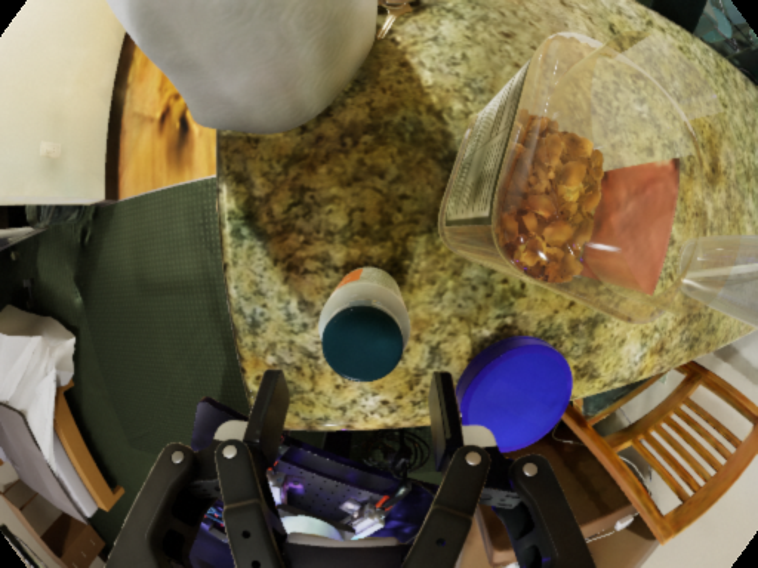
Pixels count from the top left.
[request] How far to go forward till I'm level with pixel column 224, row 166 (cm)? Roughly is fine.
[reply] 15 centimetres
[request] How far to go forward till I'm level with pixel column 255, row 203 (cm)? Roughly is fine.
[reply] 14 centimetres
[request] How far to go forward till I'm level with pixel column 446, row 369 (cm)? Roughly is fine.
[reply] 9 centimetres
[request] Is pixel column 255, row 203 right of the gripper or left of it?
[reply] Left
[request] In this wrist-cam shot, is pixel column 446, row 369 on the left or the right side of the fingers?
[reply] Right
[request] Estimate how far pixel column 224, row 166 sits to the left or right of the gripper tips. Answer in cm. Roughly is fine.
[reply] 12 centimetres to the left
